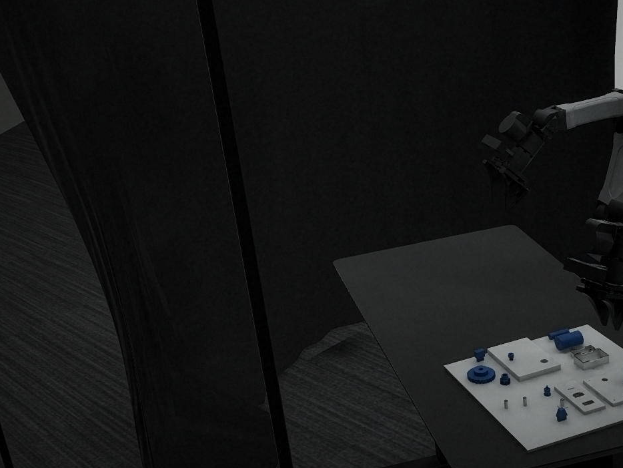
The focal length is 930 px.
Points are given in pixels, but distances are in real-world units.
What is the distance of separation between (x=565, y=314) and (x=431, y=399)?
495 millimetres

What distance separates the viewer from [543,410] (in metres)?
1.95

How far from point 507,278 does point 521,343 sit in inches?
16.31

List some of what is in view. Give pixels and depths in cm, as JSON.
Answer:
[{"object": "large blue cylinder", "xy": [571, 339], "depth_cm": 215.1}, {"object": "blue gear", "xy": [476, 378], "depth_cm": 208.0}]

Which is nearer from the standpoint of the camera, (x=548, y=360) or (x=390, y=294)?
(x=548, y=360)

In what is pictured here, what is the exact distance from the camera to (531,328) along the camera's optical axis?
7.538ft

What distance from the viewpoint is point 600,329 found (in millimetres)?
2244

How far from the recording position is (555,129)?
7.964 feet

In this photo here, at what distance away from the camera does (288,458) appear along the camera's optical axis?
5.213 feet

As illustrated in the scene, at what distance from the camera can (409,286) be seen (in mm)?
2619

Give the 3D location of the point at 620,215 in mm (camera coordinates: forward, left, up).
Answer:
(1930, -642, 39)

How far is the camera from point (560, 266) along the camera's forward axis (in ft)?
8.54

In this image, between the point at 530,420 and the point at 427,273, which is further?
the point at 427,273

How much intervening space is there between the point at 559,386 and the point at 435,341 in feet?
1.25

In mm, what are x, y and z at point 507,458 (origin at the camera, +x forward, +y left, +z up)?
(1820, -384, -438)

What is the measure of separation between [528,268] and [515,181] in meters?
0.32

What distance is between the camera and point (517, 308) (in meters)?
2.40

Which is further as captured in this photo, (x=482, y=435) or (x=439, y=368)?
(x=439, y=368)
